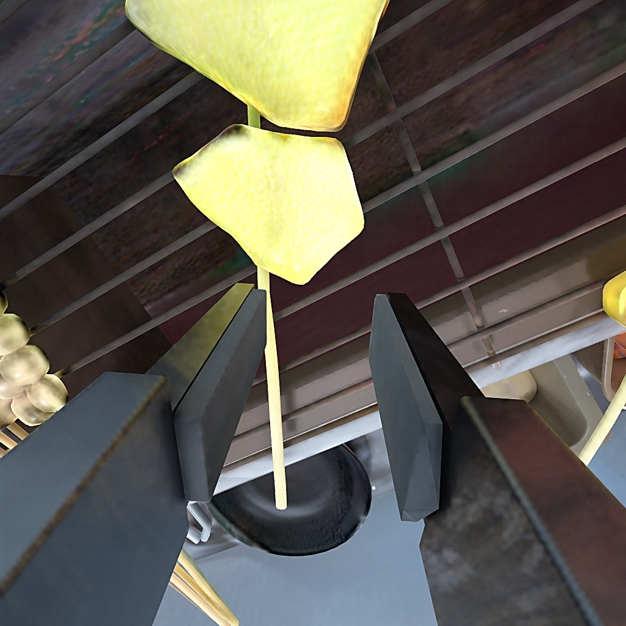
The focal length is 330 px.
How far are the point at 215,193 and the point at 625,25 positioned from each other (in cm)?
33.1

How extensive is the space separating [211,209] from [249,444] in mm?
122

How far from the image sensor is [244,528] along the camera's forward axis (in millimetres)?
451

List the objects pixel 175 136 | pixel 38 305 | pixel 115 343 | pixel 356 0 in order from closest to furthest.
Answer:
1. pixel 356 0
2. pixel 115 343
3. pixel 38 305
4. pixel 175 136

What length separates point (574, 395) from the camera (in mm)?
298

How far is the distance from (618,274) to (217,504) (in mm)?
473

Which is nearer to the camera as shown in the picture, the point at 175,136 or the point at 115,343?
the point at 115,343

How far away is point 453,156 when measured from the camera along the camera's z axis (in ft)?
0.363

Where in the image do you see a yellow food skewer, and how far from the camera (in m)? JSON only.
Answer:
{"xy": [590, 452], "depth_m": 0.133}

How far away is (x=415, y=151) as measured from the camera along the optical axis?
0.885ft

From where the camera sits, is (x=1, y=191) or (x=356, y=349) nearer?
(x=356, y=349)

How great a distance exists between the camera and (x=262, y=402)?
6.40 inches

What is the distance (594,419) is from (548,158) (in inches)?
9.19

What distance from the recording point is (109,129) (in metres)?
0.270

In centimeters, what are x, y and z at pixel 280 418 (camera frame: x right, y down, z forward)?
(-1.3, 4.2, 13.2)

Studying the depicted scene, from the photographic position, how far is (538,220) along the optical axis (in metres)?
0.185

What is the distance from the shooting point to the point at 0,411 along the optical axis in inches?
5.41

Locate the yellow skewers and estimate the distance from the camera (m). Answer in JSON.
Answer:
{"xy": [305, 62], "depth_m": 0.087}

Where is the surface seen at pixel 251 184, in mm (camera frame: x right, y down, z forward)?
(-18, -37, 97)
